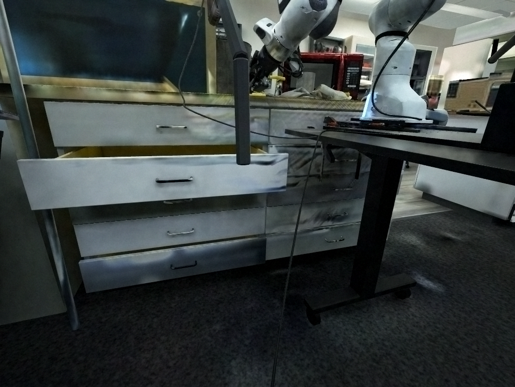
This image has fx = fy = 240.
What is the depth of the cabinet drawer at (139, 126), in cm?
83.1
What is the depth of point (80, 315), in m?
0.987
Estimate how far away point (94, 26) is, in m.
0.776
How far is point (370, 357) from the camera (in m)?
0.841
